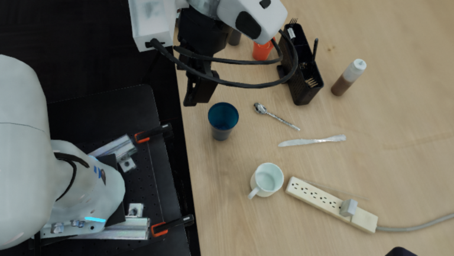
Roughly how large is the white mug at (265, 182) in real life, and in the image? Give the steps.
Actual size ≈ 9.4 cm
Edge pixels: (265, 163), (265, 196)
Size in pixels = 196 − 163 = 33 px
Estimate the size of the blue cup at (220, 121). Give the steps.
Actual size ≈ 8.6 cm
Edge pixels: (209, 124), (238, 117)
Size in pixels = √((238 − 209)² + (124 − 117)²) = 30 px
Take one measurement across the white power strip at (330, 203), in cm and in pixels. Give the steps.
Actual size ≈ 26.4 cm
Edge pixels: (288, 183), (376, 226)
Size in pixels = √((376 − 288)² + (226 − 183)²) = 98 px
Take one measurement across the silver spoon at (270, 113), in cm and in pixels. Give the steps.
Actual size ≈ 16.9 cm
Edge pixels: (253, 105), (300, 128)
Size in pixels = √((300 − 253)² + (128 − 105)²) = 52 px
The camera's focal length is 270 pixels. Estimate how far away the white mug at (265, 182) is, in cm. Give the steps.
Distance = focal length × actual size ÷ size in pixels = 270 × 9.4 ÷ 33 = 76.9 cm
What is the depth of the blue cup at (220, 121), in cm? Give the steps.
Distance = focal length × actual size ÷ size in pixels = 270 × 8.6 ÷ 30 = 77.4 cm
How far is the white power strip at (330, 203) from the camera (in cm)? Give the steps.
Distance = focal length × actual size ÷ size in pixels = 270 × 26.4 ÷ 98 = 72.7 cm
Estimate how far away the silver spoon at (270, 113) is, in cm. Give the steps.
Distance = focal length × actual size ÷ size in pixels = 270 × 16.9 ÷ 52 = 87.8 cm
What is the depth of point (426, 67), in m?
1.032
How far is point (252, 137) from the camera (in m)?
0.853
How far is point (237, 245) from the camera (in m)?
0.721
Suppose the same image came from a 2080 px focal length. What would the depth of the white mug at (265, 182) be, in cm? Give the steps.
Distance = focal length × actual size ÷ size in pixels = 2080 × 9.4 ÷ 33 = 592.5 cm
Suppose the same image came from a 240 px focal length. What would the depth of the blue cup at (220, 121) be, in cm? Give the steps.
Distance = focal length × actual size ÷ size in pixels = 240 × 8.6 ÷ 30 = 68.8 cm
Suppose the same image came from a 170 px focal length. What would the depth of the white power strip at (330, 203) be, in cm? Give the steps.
Distance = focal length × actual size ÷ size in pixels = 170 × 26.4 ÷ 98 = 45.8 cm
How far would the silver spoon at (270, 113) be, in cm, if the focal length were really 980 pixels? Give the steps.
Distance = focal length × actual size ÷ size in pixels = 980 × 16.9 ÷ 52 = 318.5 cm
